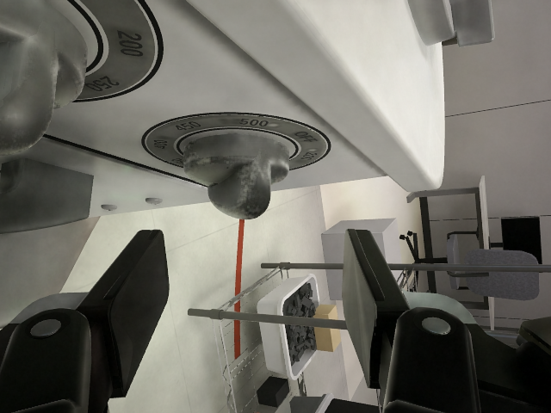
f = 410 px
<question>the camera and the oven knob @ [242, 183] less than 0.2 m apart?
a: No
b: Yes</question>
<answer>b</answer>
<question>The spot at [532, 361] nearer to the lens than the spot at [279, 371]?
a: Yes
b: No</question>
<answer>a</answer>
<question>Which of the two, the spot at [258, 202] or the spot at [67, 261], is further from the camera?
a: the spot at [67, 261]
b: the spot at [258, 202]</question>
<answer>a</answer>
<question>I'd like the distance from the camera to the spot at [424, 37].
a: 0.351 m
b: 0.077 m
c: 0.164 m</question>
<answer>c</answer>
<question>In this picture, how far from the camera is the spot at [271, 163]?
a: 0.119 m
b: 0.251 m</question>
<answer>a</answer>
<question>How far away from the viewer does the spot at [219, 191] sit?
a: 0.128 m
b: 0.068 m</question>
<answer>a</answer>
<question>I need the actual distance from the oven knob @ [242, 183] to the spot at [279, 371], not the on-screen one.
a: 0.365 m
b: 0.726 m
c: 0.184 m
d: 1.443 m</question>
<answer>d</answer>
